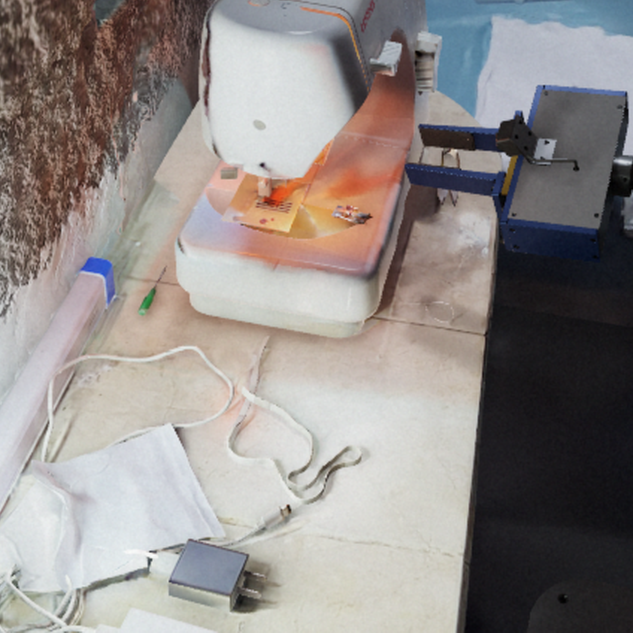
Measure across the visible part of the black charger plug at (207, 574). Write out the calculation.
Real size ≈ 6.4 cm
Endpoints: (152, 559), (243, 584)
Size in pixels = √((243 - 152)² + (584 - 559)²) = 94 px
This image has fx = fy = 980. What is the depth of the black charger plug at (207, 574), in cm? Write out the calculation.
Distance = focal length · real size / size in pixels = 980 · 6.4 / 94 = 66.7 cm
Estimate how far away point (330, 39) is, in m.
0.74
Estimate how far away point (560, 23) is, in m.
1.73
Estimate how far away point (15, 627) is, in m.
0.62
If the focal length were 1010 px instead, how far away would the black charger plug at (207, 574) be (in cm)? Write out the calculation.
Distance = focal length · real size / size in pixels = 1010 · 6.4 / 94 = 68.8 cm
